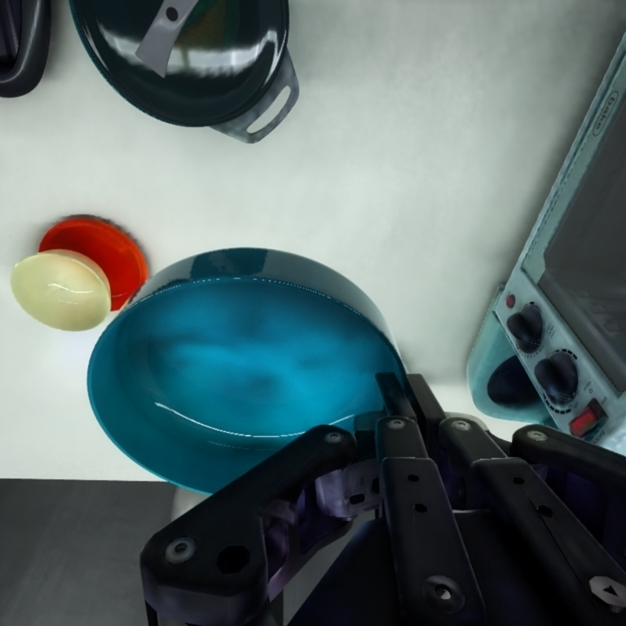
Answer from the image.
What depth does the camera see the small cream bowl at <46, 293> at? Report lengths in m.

0.409 m.

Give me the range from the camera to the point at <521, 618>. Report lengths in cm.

6.9 cm.

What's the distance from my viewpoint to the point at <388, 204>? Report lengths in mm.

382 mm.

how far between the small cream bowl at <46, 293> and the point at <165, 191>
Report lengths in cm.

15.2 cm.

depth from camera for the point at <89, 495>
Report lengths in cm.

82.2 cm.

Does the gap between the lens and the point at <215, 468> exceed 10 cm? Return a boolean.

True

